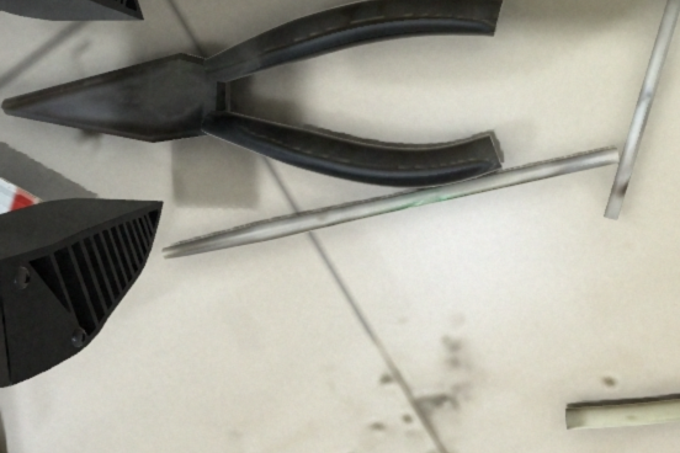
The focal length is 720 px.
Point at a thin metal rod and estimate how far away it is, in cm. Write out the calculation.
Position in the image: (500, 181)
Opposite edges: (162, 254), (618, 152)
Size in the image = sqrt((618 - 162)**2 + (254 - 152)**2) = 467 px
True size ~ 14.8 cm
Distance from the camera = focal length * true size / size in the image = 720 * 14.8 / 467 = 22.8 cm
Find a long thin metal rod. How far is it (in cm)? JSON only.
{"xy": [639, 115], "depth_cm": 20.7}
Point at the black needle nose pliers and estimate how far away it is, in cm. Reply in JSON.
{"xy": [203, 95], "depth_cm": 22.1}
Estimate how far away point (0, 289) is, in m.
0.119
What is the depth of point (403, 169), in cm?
21.3
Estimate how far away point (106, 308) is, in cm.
15.2
